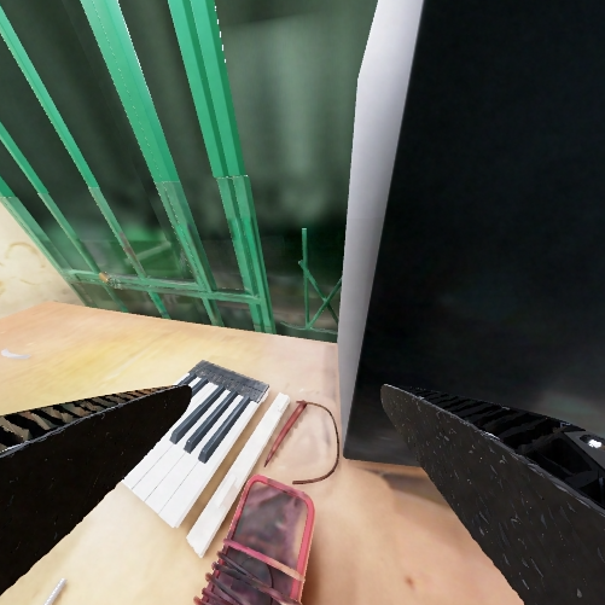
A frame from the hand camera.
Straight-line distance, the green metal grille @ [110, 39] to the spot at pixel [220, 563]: 71.8 centimetres.
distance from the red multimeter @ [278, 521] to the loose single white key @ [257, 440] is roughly 9.7 centimetres
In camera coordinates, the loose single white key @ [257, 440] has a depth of 26.4 centimetres.
